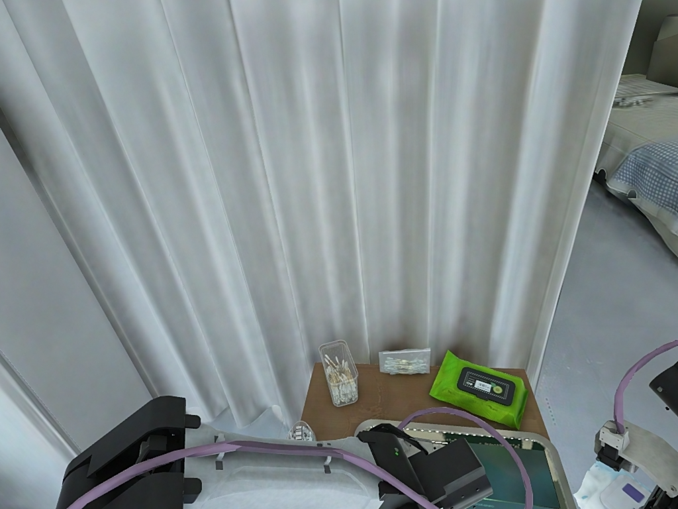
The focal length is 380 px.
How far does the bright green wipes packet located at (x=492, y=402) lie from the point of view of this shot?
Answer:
I'd estimate 72.6 cm.
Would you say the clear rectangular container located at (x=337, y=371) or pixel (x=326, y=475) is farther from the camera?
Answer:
The clear rectangular container located at (x=337, y=371), by depth.
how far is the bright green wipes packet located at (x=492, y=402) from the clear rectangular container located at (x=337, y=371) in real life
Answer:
~30.5 cm
